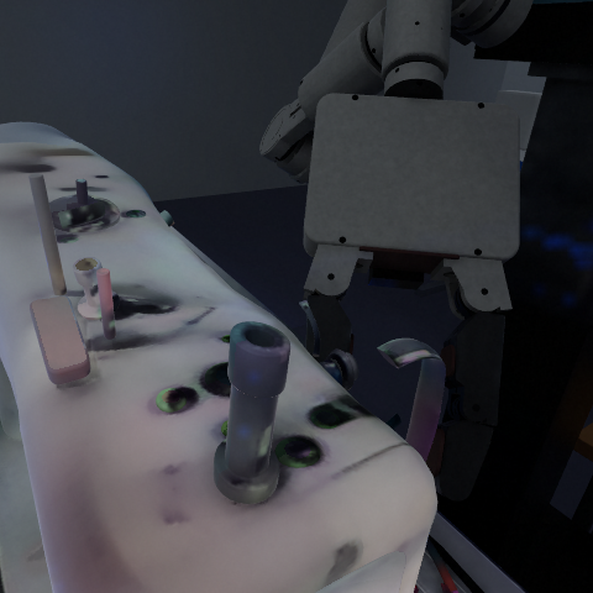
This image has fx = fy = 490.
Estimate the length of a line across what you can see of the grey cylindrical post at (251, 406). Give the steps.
Actual size ≈ 4.1 cm
Edges: (243, 503), (259, 322)
Size in pixels = sqrt((259 - 243)^2 + (503 - 322)^2) = 182 px
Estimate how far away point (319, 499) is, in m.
0.112
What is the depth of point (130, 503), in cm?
11.4
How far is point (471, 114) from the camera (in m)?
0.376
